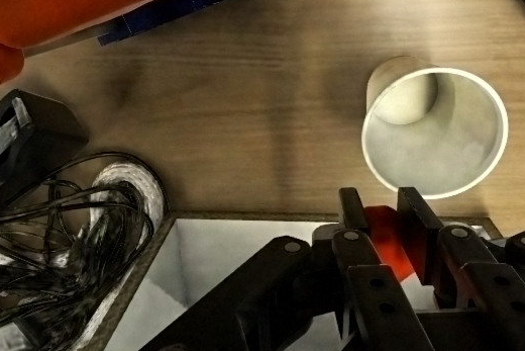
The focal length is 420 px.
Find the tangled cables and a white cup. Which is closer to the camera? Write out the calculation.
Tangled cables: at (113, 226), depth ≈ 40.7 cm
White cup: at (431, 113), depth ≈ 35.3 cm
Comparison: 35.3 < 40.7
Answer: white cup
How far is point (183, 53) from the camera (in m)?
0.356
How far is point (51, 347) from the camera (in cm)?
46.6
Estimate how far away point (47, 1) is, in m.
0.105
